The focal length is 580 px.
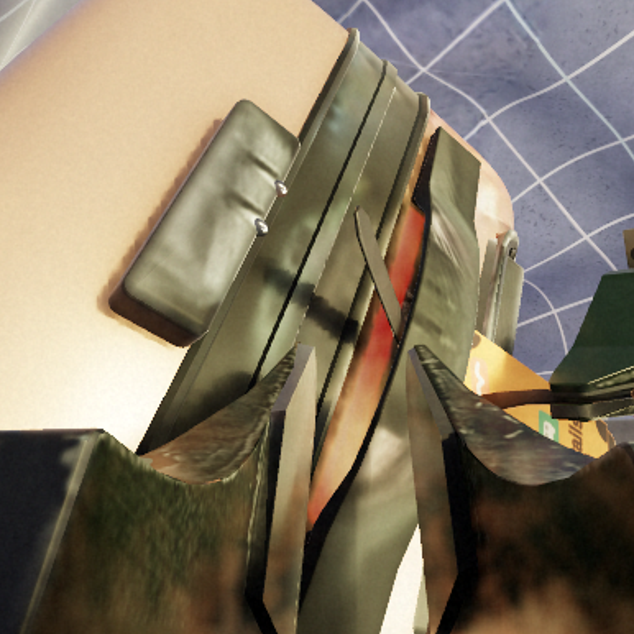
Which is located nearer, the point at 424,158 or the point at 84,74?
the point at 84,74

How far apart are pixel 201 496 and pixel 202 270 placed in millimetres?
100

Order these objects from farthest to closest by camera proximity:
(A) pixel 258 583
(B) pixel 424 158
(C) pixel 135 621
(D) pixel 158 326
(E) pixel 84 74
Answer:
(B) pixel 424 158 → (E) pixel 84 74 → (D) pixel 158 326 → (A) pixel 258 583 → (C) pixel 135 621

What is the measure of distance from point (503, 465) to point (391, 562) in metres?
0.10

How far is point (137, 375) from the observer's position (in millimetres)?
147

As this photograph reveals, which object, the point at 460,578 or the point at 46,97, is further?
the point at 46,97

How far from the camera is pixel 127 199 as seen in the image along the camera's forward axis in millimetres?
163

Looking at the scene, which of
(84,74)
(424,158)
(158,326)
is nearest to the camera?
(158,326)

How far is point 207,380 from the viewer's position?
0.16 m

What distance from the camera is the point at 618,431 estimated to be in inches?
20.82

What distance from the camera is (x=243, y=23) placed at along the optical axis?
20.9cm

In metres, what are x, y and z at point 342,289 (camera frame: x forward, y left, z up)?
(0.193, -0.009, 0.009)

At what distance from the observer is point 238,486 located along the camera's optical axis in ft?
0.24

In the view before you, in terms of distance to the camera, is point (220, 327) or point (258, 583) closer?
point (258, 583)

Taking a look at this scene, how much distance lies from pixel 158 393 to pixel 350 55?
0.517ft

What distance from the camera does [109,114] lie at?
0.556ft

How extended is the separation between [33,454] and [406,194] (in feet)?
0.68

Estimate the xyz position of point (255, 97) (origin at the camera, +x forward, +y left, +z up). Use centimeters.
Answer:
(19.9, 2.1, 7.5)

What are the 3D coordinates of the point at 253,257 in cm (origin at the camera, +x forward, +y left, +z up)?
(17.6, 1.9, 1.8)

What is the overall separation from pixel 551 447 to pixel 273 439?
0.04 m

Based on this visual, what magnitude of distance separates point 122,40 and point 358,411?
0.14 m

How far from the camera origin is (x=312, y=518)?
0.16m

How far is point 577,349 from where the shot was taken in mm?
187
